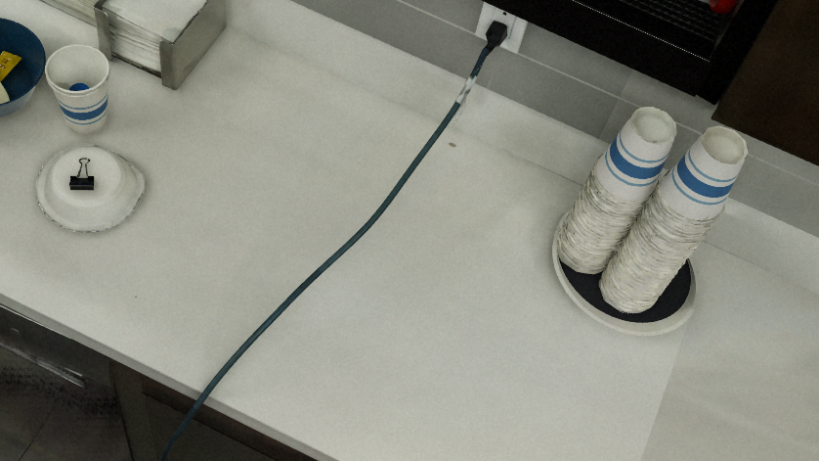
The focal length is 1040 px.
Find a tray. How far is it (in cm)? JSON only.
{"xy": [661, 317], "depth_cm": 155.1}
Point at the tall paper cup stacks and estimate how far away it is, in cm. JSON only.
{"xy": [626, 170], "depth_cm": 136.5}
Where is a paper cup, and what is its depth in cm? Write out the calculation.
Pixel: (77, 67)
Edges: (45, 69), (109, 69)
Apparent size = 109 - 45 = 64 px
Physical size: about 8.8 cm
Depth = focal length * physical size / apparent size = 1040 * 8.8 / 64 = 143.0 cm
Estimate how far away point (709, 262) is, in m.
1.648
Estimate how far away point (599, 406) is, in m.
1.491
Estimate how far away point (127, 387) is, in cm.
153.8
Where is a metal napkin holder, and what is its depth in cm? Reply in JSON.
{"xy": [173, 69], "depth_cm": 161.3}
